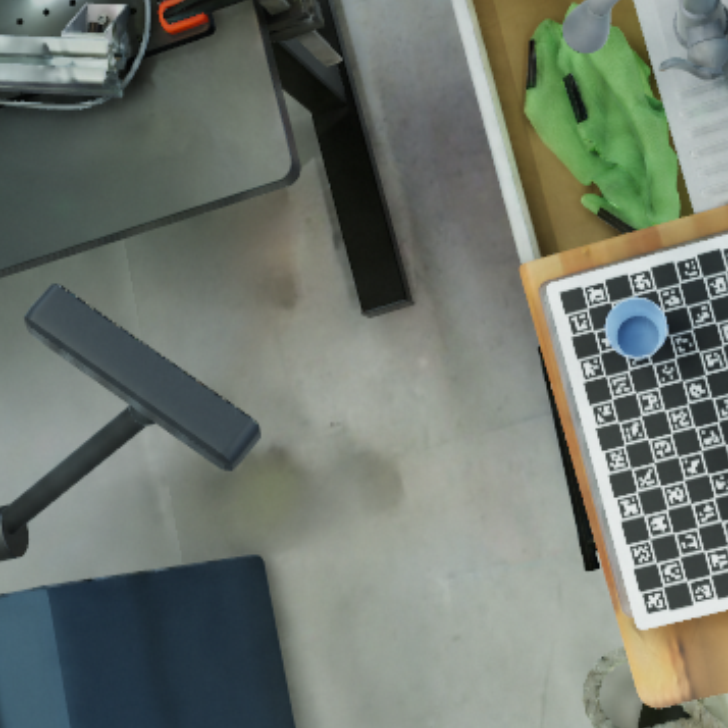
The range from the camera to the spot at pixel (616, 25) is 1.39 m.
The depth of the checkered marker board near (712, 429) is 1.20 m.
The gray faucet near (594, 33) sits 1.14 m from the camera.
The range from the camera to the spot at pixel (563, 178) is 1.37 m.
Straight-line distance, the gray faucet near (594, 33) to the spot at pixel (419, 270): 0.79 m.
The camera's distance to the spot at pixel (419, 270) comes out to 1.91 m.
